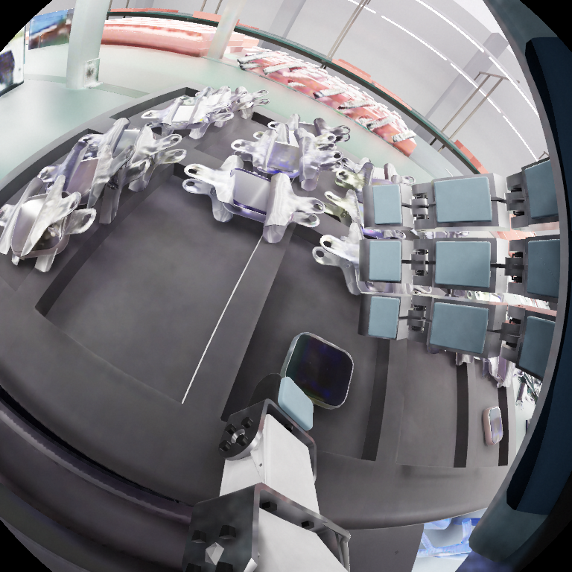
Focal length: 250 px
### What distance separates the spot at pixel x=291, y=140 from the clamped watch case @ x=42, y=226, in millimetres?
Around 249 mm

### Order the clamped watch case @ x=42, y=226 and the spot at pixel x=432, y=412 by distance to the camera: which is closest?
The clamped watch case @ x=42, y=226

### Estimate depth: the spot at pixel x=29, y=161. Report lengths in millimetres.
Around 115 mm

